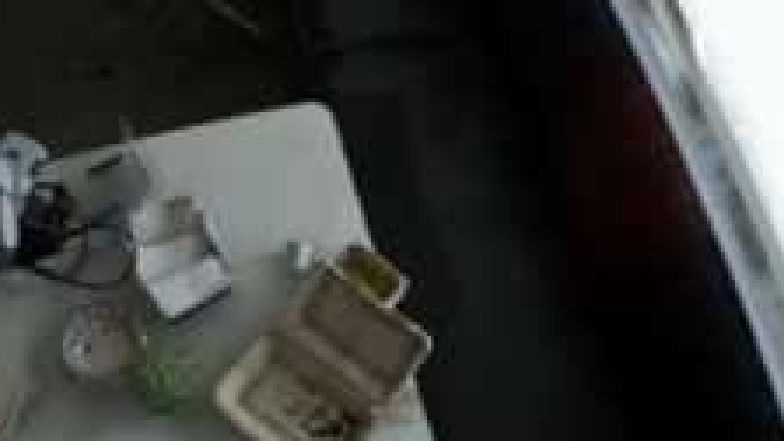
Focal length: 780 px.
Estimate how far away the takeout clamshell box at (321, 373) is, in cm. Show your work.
Real size ≈ 22.0 cm
Edges: (270, 335), (377, 414)
Size in the image = √((377 - 270)² + (414 - 335)²) = 133 px
Depth = focal length × real size / size in the image = 780 × 22.0 / 133 = 129.0 cm
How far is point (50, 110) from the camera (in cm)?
213.8
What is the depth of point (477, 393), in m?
1.597
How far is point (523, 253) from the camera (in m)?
1.727
